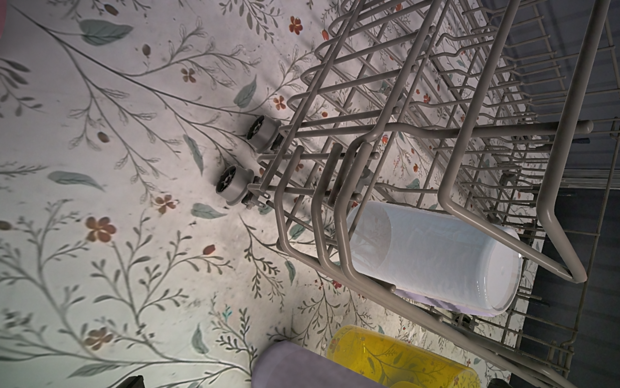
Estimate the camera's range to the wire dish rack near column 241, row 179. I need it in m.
0.265 m.

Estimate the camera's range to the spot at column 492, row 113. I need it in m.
0.612 m.

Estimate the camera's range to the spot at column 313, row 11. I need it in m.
0.340 m.

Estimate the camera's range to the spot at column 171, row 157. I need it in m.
0.261 m.

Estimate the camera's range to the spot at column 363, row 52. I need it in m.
0.231 m.

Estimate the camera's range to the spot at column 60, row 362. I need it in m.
0.224 m.

